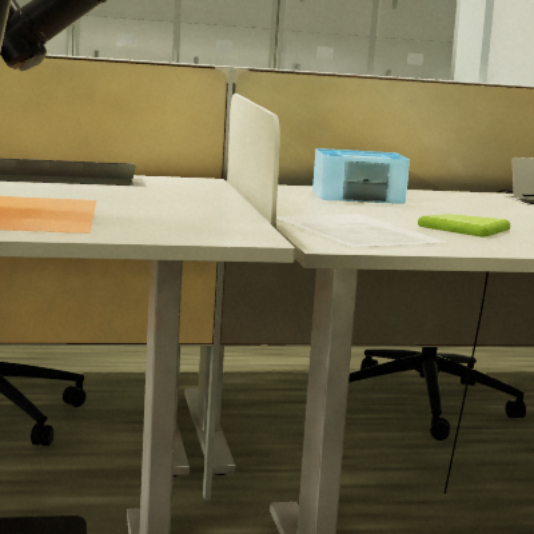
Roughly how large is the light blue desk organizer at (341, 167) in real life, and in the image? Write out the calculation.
True size ≈ 21.8 cm
Opposite edges: (313, 173), (408, 179)
Size in pixels = √((408 - 313)² + (179 - 173)²) = 95 px
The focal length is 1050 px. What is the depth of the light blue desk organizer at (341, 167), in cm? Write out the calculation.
Depth = focal length × true size / size in pixels = 1050 × 21.8 / 95 = 240.9 cm
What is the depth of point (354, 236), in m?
1.918
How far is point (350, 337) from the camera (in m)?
2.158
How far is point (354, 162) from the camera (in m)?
2.336
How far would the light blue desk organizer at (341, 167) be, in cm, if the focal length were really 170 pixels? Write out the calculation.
Depth = focal length × true size / size in pixels = 170 × 21.8 / 95 = 39.0 cm
